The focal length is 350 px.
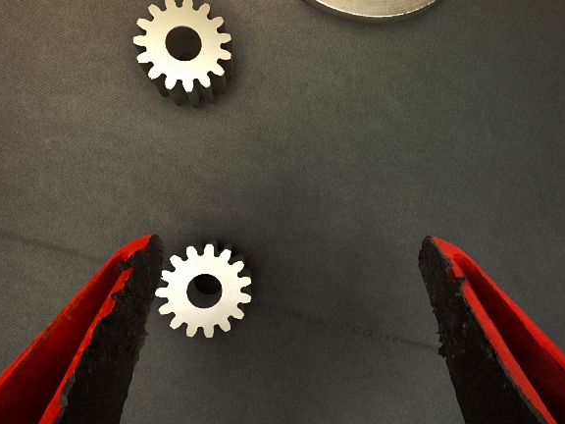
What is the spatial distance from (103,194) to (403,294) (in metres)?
0.17

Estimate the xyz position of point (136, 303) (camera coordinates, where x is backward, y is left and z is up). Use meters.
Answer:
(-0.087, 0.036, -0.022)

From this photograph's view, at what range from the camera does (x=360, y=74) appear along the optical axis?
0.19m

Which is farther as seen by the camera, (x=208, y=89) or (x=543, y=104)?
(x=543, y=104)

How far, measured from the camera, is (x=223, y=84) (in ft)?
0.55

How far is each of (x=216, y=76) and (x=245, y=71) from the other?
0.03 m

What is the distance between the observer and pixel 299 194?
0.19m

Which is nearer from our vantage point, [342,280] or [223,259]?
[223,259]

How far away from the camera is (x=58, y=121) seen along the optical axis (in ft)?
0.57

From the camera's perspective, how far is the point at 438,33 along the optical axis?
19.8 centimetres

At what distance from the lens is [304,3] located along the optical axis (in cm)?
18.8

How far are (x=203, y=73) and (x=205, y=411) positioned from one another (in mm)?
166

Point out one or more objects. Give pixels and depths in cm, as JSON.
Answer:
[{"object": "silver gear", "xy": [187, 301], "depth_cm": 15.6}]

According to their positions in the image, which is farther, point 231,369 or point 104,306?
point 231,369

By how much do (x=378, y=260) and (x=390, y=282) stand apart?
1.4cm

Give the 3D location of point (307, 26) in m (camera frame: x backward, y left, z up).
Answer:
(-0.188, -0.014, 0.099)

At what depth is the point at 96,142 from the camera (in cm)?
17.6

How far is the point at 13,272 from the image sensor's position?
0.17 metres
